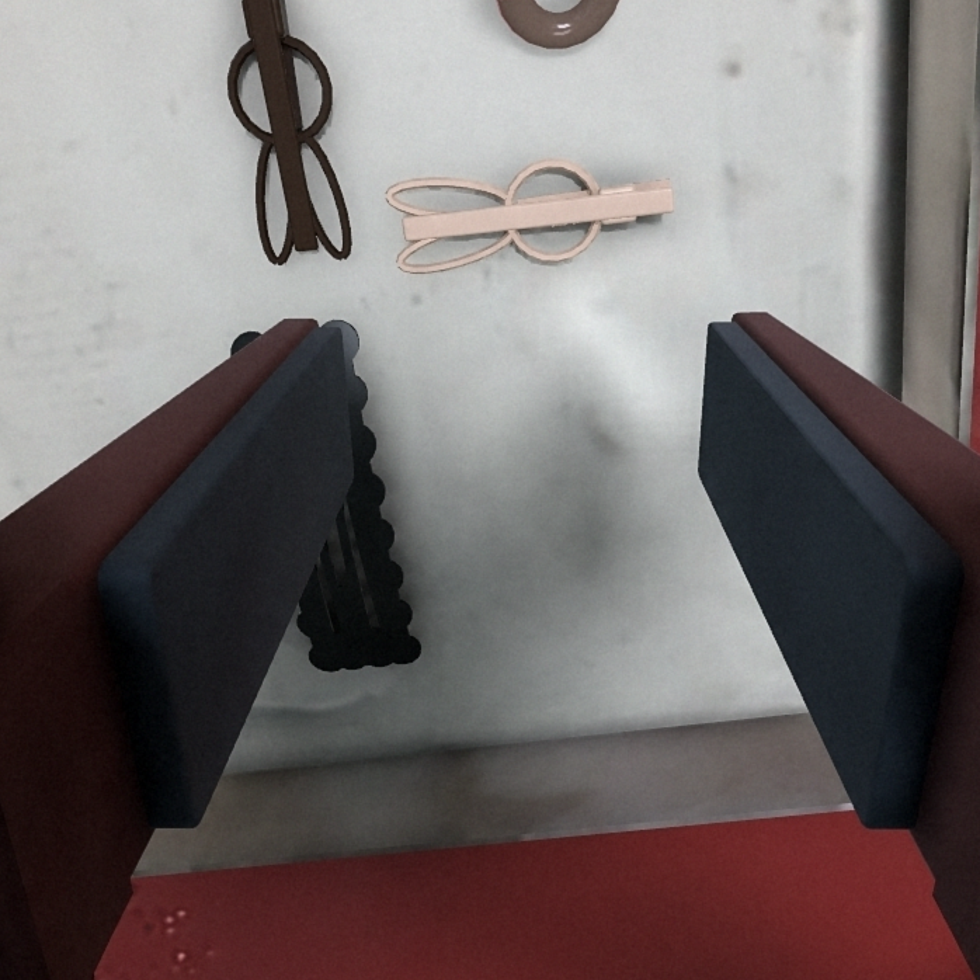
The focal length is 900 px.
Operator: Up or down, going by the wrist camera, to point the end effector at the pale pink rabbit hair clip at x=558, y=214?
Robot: Up.
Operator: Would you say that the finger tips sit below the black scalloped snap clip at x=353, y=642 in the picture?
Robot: No.
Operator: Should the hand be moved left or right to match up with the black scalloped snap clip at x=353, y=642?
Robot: Left.
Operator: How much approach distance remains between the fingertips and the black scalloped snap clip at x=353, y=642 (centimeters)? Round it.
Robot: 8 cm.
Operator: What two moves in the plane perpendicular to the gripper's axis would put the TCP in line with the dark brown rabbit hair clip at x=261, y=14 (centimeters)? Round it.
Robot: 5 cm left, 5 cm up.
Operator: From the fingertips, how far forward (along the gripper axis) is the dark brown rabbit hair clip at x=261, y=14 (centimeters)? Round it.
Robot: 7 cm.
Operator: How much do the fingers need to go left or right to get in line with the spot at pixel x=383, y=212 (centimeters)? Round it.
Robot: 3 cm left.
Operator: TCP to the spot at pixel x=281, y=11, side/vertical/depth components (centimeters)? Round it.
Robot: 4 cm left, 5 cm up, 7 cm forward.
